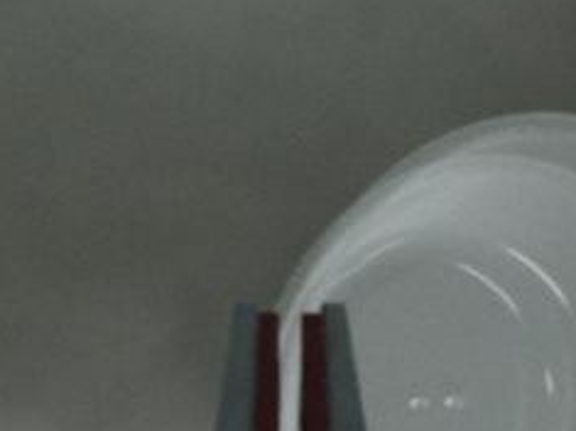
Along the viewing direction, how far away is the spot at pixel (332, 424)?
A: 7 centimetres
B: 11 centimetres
B
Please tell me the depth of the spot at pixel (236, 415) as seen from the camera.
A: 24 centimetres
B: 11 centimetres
B
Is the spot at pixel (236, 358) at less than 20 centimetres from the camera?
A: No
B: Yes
B
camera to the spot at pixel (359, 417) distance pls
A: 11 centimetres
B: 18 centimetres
A
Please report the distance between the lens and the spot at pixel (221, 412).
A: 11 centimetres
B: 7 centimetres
A
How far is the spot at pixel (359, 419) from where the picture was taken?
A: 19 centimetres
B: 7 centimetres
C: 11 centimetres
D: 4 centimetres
C
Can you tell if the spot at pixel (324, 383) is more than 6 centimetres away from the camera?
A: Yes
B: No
A
